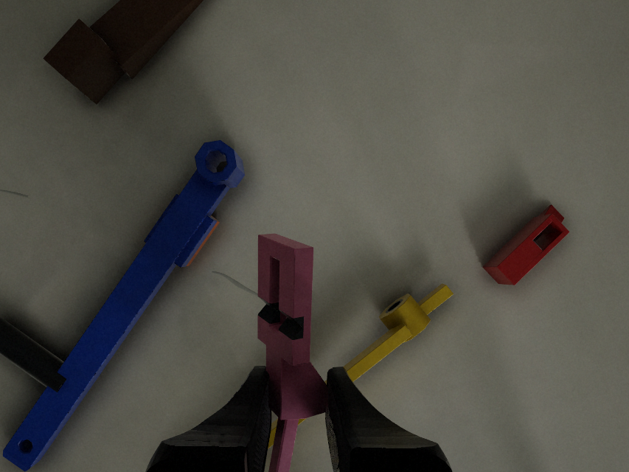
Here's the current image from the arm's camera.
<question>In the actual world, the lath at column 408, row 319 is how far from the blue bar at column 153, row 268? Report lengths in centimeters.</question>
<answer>12.4 centimeters</answer>
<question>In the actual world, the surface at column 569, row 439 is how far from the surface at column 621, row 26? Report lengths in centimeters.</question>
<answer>21.7 centimeters</answer>
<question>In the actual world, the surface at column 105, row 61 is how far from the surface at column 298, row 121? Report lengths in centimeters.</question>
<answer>9.6 centimeters</answer>
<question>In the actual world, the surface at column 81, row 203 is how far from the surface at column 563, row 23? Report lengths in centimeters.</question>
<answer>26.6 centimeters</answer>
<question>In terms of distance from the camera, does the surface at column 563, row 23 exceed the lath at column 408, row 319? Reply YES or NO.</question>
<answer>YES</answer>
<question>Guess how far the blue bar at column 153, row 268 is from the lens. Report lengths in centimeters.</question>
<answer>22.5 centimeters</answer>
